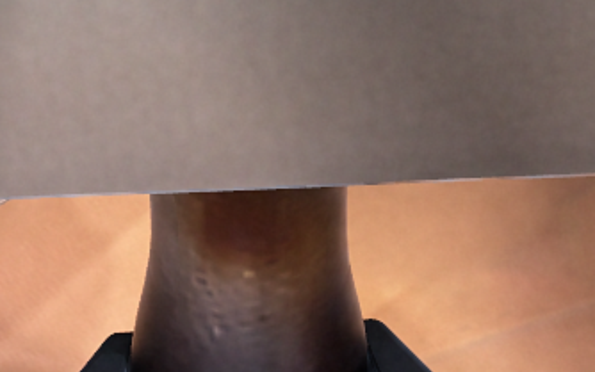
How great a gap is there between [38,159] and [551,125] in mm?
36

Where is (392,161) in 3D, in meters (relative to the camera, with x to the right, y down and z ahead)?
(0.007, -0.002, 0.069)

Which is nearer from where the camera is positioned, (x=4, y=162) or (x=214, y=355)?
(x=4, y=162)

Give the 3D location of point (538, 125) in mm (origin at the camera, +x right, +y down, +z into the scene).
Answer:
(17, -4, 69)

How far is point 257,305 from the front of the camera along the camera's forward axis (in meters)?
0.090

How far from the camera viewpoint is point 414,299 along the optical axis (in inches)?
8.58

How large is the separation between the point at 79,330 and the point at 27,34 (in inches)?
6.49

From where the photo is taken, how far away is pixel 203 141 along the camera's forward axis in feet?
0.219

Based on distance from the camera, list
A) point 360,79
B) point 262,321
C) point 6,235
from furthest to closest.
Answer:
point 6,235 > point 262,321 > point 360,79

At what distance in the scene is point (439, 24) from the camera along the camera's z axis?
0.205 feet

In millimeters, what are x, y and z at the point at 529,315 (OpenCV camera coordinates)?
(52, 29, 223)

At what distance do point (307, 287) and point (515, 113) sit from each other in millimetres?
31

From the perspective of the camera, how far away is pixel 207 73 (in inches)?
2.49

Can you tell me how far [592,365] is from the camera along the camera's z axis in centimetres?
23.4

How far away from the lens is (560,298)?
0.221 m

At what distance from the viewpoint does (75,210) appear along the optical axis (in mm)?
197

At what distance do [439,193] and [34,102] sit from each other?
0.146 m

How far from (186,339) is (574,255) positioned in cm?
13.9

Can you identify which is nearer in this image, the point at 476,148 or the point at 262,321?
the point at 476,148

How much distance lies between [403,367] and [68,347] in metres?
0.135

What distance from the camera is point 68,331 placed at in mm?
216

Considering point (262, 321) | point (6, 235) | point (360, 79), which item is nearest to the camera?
point (360, 79)
